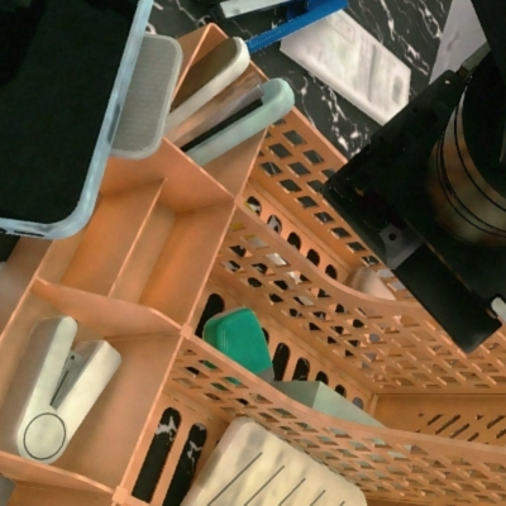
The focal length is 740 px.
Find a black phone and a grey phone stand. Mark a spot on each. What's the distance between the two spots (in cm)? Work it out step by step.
Black phone: at (34, 51), depth ≈ 33.1 cm
Grey phone stand: at (161, 51), depth ≈ 34.5 cm
Gap in the image plane ≈ 5.4 cm
Depth gap = 34.5 − 33.1 = 1.4 cm
Distance = √(gap in the image plane² + depth gap²) = √(5.4² + 1.4²) = 5.6 cm
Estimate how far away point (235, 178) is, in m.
0.42
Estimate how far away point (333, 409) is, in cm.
48.4
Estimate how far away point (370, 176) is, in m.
0.32
